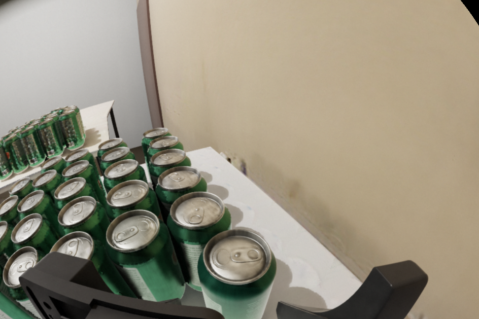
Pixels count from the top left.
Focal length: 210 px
**Where is the spot at (326,63) left-right relative to the gripper fingers, and how far?**
right: 0.145 m

**Which way is the spot at (429,261), left or right of the gripper jaws?**
right

**State whether the spot at (362,26) appears left or right of the gripper.**
right

**Along the tool's pointing axis, how far past the tip is the spot at (326,63)?**
about 0.198 m

**In the gripper's own coordinates, how far up or down is the spot at (326,63) from its approach axis?**
up: 0.233 m

**Teleop check — nudging the hand 0.09 m forward, would it still be short of the spot at (429,261)?**
no

**How far back from the lens is the spot at (362,26)?**
about 0.170 m

